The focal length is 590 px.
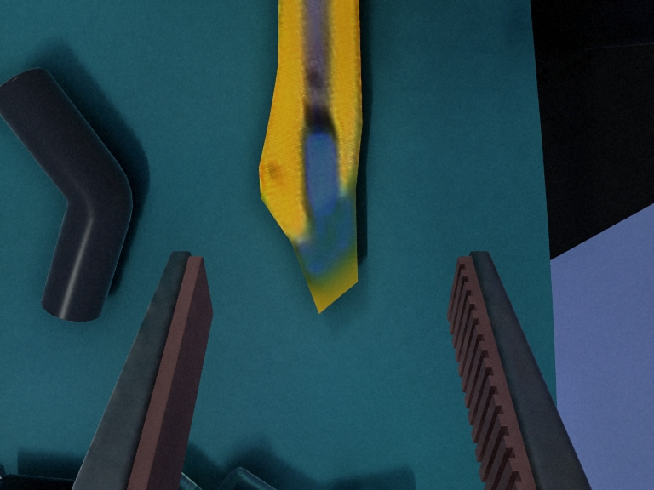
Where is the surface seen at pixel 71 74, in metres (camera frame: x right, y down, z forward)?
(-0.094, -0.063, 0.217)

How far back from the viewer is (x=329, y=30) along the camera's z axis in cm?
20.1

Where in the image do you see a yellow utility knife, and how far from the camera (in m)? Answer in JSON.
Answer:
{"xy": [318, 73], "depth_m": 0.205}

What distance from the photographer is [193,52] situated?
0.707 feet

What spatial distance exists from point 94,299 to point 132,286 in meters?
0.020

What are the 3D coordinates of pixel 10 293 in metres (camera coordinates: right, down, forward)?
(-0.130, 0.020, 0.241)

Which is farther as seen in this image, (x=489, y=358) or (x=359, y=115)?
(x=359, y=115)

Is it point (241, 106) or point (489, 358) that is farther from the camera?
point (241, 106)

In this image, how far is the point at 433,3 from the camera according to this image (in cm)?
21.2

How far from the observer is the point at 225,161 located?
0.227 metres

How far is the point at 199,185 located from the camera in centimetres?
22.9

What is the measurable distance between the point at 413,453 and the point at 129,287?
0.144 m

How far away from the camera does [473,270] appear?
12.8 cm

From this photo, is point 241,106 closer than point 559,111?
Yes

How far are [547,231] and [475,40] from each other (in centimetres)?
8.0

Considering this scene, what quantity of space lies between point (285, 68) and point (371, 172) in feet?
0.170

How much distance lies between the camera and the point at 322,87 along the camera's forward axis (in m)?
0.207

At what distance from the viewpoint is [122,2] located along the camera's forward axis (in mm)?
210
